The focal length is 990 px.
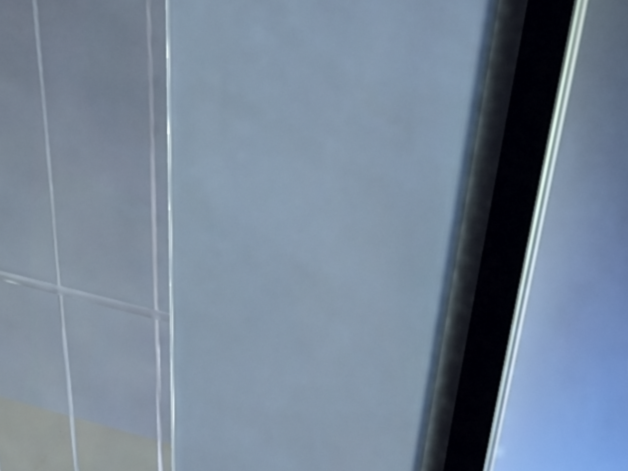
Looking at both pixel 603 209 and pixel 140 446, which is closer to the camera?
pixel 603 209

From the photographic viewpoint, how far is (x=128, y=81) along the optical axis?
84.2 centimetres

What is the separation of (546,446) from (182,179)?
0.191 feet

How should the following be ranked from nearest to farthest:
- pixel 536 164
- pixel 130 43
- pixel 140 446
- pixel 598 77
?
pixel 598 77 < pixel 536 164 < pixel 130 43 < pixel 140 446

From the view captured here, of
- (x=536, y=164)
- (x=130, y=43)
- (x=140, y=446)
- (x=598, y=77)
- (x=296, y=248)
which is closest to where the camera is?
(x=598, y=77)

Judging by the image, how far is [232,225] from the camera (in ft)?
0.416

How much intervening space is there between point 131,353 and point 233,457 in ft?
2.825

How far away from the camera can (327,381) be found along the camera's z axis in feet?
0.438

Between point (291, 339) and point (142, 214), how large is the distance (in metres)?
0.785

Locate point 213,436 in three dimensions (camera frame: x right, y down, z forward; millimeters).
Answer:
(-15, 30, 145)

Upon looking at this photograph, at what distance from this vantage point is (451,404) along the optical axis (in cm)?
16.4

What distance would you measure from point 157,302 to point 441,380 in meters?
0.825

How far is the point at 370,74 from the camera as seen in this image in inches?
4.38

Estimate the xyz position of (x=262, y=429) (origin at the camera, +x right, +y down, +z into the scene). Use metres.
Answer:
(-0.007, 0.028, 0.141)

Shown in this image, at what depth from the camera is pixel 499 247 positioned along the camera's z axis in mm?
166

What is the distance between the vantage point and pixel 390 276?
4.83 inches

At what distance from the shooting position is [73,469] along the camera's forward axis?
1095mm

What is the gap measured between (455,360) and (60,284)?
864mm

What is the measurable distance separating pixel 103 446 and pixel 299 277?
38.82 inches

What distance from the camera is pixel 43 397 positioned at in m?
1.056

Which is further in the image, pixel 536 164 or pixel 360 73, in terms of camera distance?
pixel 536 164

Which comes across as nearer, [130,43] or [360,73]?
[360,73]

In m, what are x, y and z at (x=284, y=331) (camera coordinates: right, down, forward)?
(-0.004, 0.013, 0.132)
